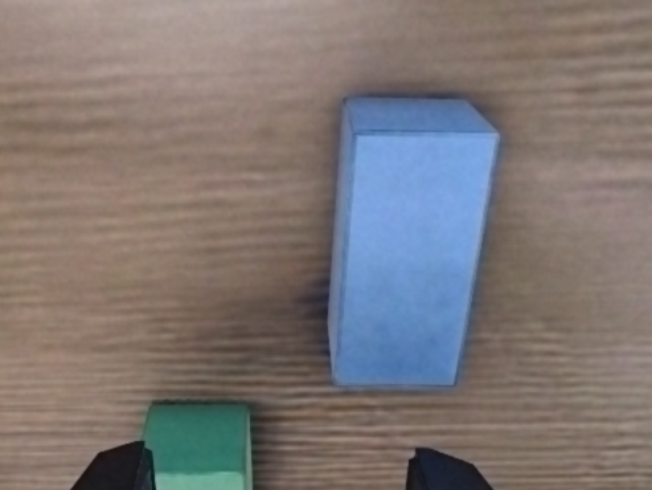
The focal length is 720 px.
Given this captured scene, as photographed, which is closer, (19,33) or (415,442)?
(19,33)

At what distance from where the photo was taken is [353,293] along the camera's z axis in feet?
0.51

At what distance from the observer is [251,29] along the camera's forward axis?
0.525ft

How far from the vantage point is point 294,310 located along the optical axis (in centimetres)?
19.0

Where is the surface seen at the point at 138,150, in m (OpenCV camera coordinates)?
(-0.045, -0.022, 0.169)

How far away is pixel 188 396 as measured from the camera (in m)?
0.20

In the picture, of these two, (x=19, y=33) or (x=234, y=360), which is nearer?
(x=19, y=33)

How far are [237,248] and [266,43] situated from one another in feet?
0.17

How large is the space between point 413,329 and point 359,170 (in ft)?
0.13

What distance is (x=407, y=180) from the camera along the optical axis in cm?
14.6

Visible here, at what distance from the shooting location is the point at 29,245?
0.18 m

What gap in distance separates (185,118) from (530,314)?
0.10 meters

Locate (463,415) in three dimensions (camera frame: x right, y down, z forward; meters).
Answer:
(0.039, 0.049, 0.207)

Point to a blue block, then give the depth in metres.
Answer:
[388, 236], 0.151 metres

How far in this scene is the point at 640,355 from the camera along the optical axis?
20.2cm

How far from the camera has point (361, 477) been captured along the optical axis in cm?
21.5

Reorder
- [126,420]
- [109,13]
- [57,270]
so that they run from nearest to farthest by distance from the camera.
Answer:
[109,13] < [57,270] < [126,420]

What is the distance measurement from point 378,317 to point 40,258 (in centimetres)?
8.8
